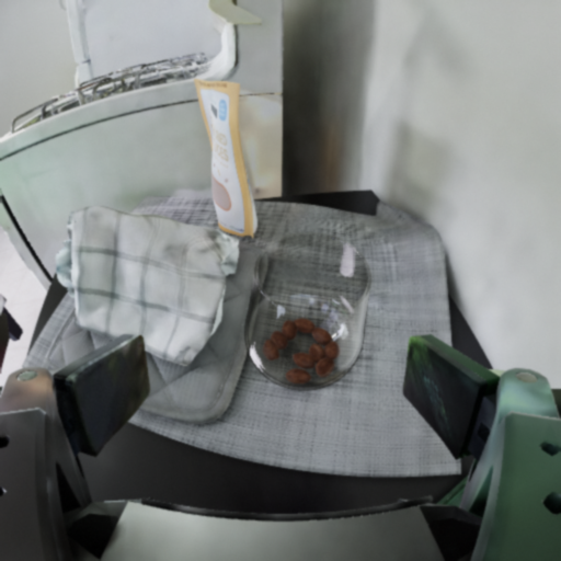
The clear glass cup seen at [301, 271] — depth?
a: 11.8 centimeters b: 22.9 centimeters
b

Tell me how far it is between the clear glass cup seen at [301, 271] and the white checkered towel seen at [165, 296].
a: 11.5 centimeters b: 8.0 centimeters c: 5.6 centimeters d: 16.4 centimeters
a

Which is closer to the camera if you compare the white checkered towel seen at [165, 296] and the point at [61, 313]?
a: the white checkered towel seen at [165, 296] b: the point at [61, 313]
a

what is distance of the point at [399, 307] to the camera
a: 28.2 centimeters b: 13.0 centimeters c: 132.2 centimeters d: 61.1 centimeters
a

